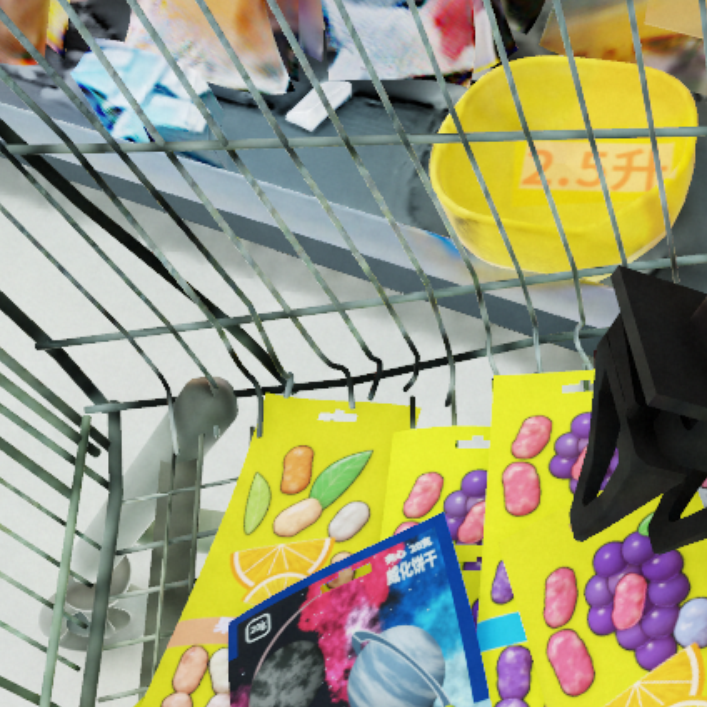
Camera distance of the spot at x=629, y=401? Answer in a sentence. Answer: Along the camera's viewing axis, the spot at x=629, y=401 is 0.461m out.
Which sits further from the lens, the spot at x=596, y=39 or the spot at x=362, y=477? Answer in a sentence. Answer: Of the spot at x=362, y=477 and the spot at x=596, y=39, the more remote from the camera is the spot at x=596, y=39.
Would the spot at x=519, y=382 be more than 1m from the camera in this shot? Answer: No
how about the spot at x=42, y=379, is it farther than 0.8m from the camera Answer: Yes
